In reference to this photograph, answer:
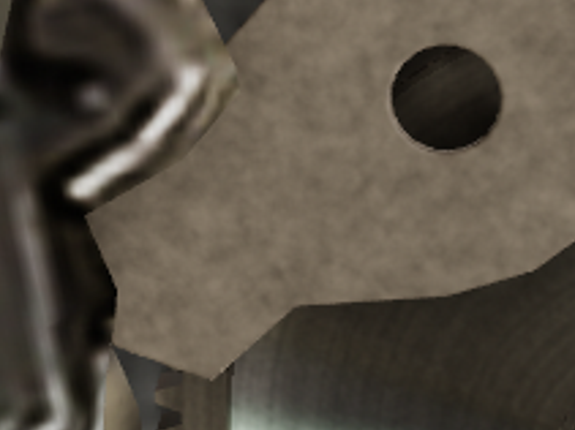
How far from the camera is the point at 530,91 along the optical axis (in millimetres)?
201

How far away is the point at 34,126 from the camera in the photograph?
207mm

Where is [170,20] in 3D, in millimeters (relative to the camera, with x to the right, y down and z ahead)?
(-13, -21, 202)

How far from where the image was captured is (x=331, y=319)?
222 mm

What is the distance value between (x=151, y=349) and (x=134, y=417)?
0.02m

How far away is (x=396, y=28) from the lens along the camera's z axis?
0.662 ft

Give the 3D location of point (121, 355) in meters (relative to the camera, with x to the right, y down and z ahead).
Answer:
(-0.021, 0.018, 0.238)

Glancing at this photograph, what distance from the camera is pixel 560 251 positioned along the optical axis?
0.20 m

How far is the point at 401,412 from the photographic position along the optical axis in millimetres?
222

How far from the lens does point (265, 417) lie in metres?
0.23

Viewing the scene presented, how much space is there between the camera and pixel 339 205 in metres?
0.21

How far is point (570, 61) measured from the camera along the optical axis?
20.0 centimetres

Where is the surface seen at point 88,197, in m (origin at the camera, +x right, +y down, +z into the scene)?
(-0.022, -0.002, 0.208)
